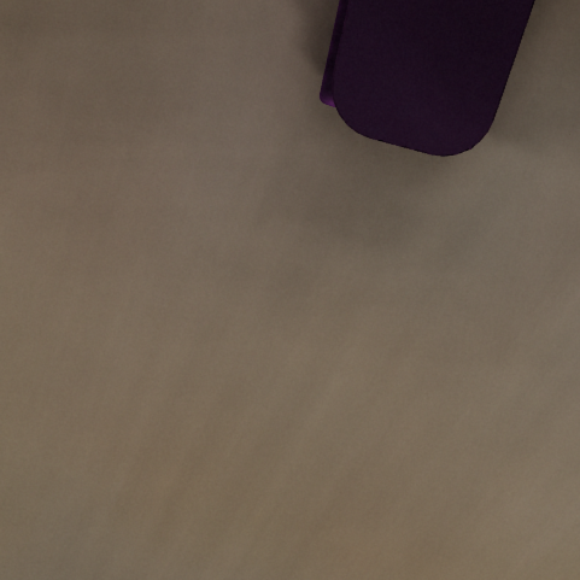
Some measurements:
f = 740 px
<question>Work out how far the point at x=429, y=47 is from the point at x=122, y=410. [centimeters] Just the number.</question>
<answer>13.1</answer>
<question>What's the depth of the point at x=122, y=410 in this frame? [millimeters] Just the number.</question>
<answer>207</answer>
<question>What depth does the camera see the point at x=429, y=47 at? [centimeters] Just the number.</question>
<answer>12.1</answer>
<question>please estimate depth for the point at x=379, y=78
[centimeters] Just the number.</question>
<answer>12.5</answer>
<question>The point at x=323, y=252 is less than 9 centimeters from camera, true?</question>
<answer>no</answer>
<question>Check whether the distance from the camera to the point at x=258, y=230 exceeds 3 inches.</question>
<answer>yes</answer>
